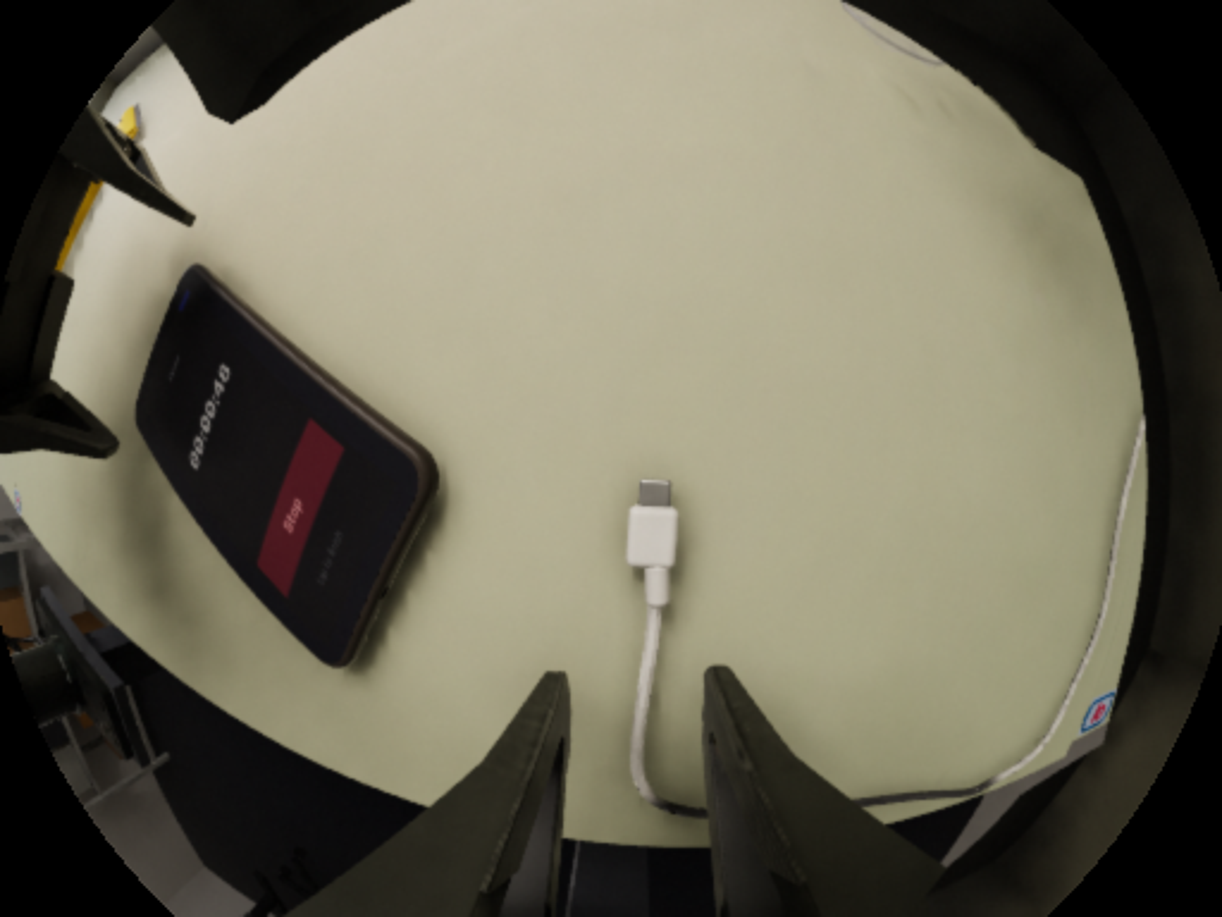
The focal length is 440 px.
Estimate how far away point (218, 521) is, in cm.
11.3
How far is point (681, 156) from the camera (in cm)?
11.5
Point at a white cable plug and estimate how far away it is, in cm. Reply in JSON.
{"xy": [655, 509], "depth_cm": 10.9}
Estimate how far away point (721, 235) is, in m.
0.115
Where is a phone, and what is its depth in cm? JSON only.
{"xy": [235, 388], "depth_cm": 11.2}
